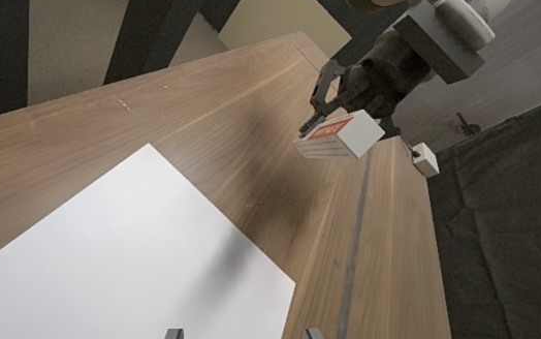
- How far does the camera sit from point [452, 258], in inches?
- 32.8 inches
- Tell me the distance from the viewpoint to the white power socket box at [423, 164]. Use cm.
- 100.8 centimetres
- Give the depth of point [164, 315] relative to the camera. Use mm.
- 245 millimetres
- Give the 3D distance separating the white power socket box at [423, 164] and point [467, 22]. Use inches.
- 32.1 inches
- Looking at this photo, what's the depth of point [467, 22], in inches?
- 10.7 inches
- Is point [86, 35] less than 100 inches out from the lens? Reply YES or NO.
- YES
